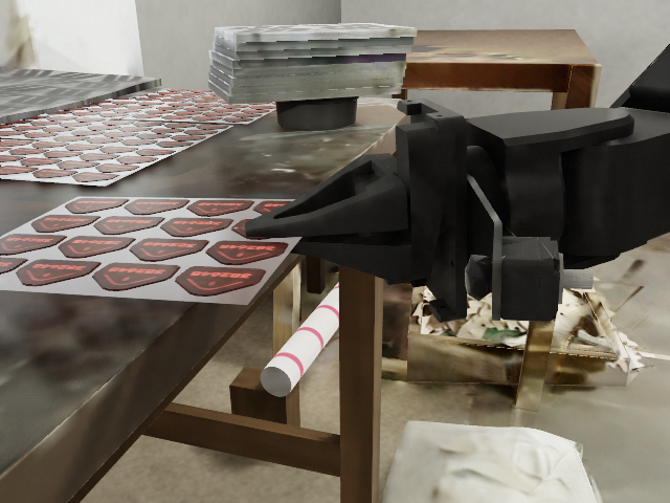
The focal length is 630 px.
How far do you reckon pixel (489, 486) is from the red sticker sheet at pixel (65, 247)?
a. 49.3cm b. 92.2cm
b
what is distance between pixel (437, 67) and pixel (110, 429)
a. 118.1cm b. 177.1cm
a
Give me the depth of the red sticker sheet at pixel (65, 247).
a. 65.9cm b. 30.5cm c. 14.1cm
b
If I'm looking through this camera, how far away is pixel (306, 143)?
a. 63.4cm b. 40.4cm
a
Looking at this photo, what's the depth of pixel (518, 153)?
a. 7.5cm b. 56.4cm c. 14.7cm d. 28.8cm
d
